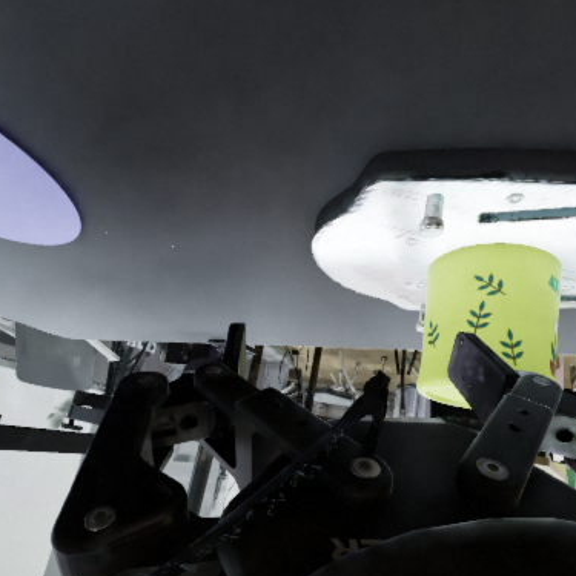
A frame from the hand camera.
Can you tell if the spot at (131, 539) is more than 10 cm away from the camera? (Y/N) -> N
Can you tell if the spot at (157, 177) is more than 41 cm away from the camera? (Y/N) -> N
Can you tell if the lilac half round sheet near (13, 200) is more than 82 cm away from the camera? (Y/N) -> N
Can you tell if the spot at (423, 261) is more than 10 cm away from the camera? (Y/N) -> Y
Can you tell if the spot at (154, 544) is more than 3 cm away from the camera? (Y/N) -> Y
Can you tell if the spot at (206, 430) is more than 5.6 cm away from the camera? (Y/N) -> Y
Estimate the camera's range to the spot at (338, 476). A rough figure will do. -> The depth is 7 cm.
